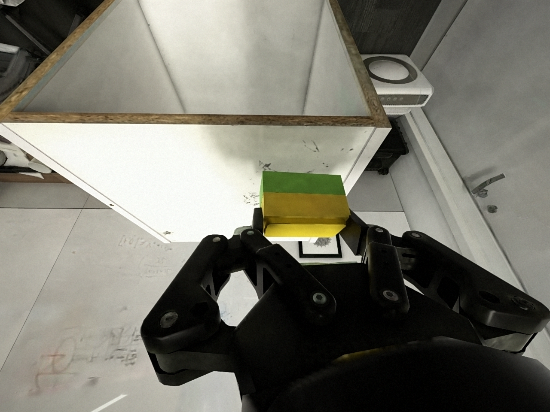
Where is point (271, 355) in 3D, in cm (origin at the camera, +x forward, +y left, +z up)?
(5.7, 0.1, -4.3)

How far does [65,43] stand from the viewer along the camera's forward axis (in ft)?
0.670

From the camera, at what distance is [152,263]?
1.154 meters

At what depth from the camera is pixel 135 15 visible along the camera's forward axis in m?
0.299

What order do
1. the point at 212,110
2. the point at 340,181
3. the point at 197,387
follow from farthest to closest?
the point at 197,387 > the point at 212,110 > the point at 340,181

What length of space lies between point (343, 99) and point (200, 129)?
0.165 m

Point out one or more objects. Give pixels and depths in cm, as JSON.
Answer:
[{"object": "green block", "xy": [295, 180], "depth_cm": 15.2}, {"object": "yellow block", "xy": [295, 210], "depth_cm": 13.9}]

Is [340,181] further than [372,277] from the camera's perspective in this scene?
Yes

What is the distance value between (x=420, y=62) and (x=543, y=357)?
5.550ft

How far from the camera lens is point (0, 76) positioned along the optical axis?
0.805m

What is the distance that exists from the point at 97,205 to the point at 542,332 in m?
2.341

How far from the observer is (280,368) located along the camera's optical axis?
53 millimetres

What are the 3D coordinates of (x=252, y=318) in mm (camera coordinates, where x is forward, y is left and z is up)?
(67, 8, -38)

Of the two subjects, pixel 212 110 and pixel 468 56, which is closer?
pixel 212 110

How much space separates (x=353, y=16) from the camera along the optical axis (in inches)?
45.91

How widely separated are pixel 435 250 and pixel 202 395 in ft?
4.002

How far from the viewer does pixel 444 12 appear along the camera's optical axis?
1.151 meters

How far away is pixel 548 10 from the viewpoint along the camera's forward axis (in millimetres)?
781
